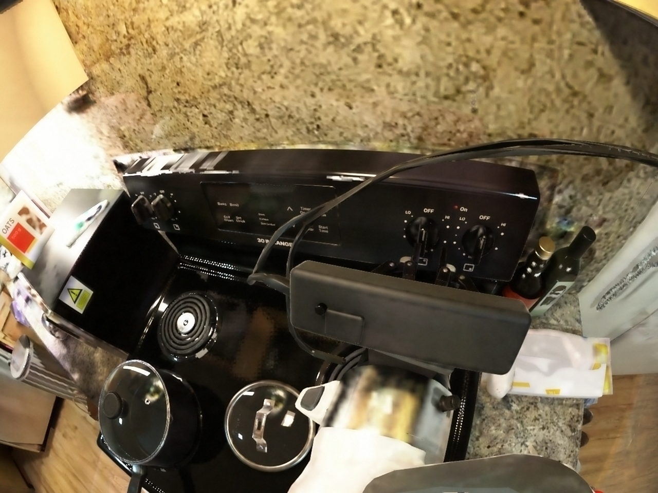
**Question:** depth of the stove knob at (x=426, y=225)
**Answer:** approx. 34.0 cm

**Question:** How much extra depth does the glass lid at (x=256, y=442) have over pixel (x=424, y=383)?
**Answer:** approx. 25.6 cm

**Question:** Tell me how far into the scene pixel (x=122, y=314) sits, measured from the camera.
**Answer:** approx. 59.5 cm

**Question:** Please tell me the depth of the black pot at (x=183, y=417) as seen from the camera.
**Answer:** approx. 40.6 cm

**Question:** camera to pixel (x=481, y=136) longer than camera to pixel (x=40, y=259)?
**Answer:** no

